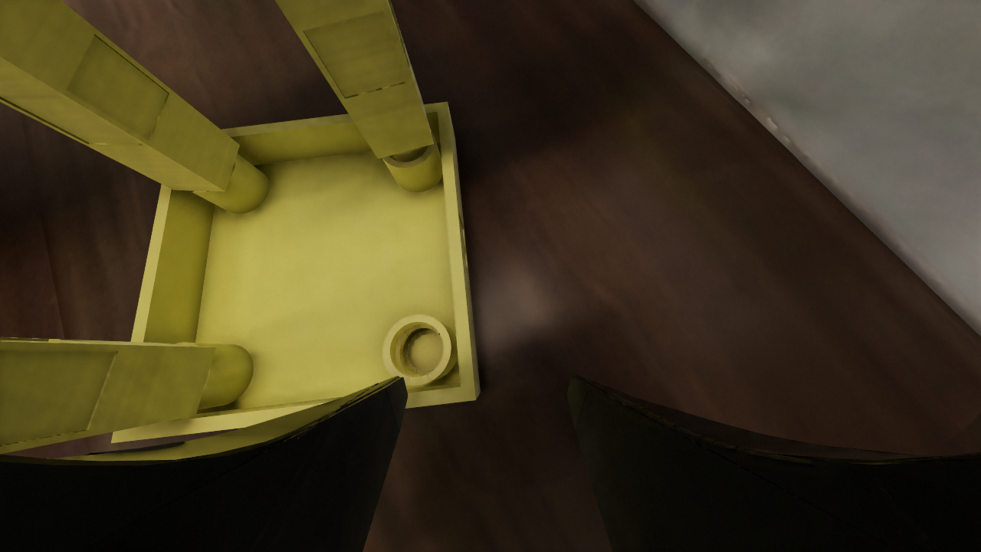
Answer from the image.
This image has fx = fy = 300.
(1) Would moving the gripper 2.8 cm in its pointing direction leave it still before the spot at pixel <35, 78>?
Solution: yes
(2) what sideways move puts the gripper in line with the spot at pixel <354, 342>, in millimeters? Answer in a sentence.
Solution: Laterally, the spot at pixel <354, 342> lies away from the gripper tips by 73 mm to the left.
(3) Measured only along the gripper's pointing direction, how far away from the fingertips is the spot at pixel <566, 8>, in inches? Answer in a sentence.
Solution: The forward distance from the fingertips along the tool axis to the spot at pixel <566, 8> is 9.0 in.
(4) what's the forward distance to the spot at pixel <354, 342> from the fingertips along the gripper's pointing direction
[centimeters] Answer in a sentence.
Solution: Only counting the approach direction, the spot at pixel <354, 342> is forward of the fingertip plane by 4.6 cm.
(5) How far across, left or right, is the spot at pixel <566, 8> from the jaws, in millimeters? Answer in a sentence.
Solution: The TCP must translate sideways to align with the spot at pixel <566, 8>, by 60 mm to the right.
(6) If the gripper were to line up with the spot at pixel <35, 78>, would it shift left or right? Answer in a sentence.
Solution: Aligning the TCP with the spot at pixel <35, 78> requires a shift to the left.
